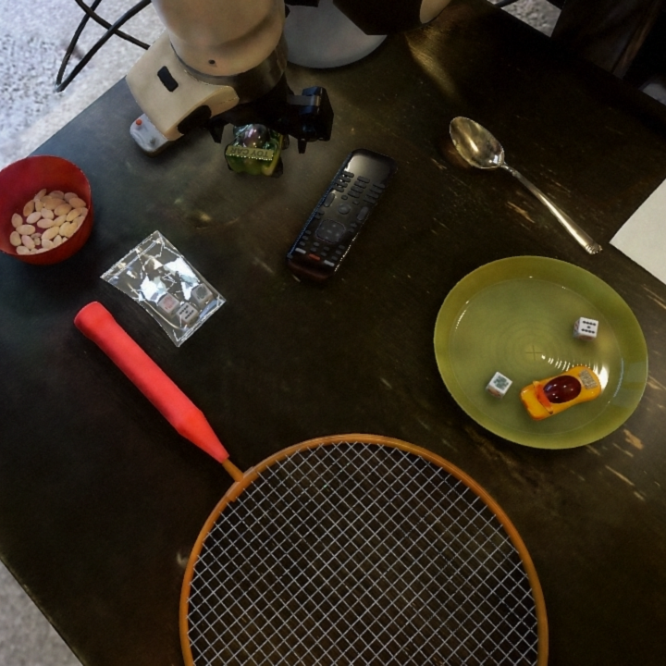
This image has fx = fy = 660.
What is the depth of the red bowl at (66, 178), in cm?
72.1
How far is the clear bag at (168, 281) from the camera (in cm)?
68.1
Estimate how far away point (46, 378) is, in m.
0.654
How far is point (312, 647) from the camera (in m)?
0.539
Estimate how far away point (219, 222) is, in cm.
70.0
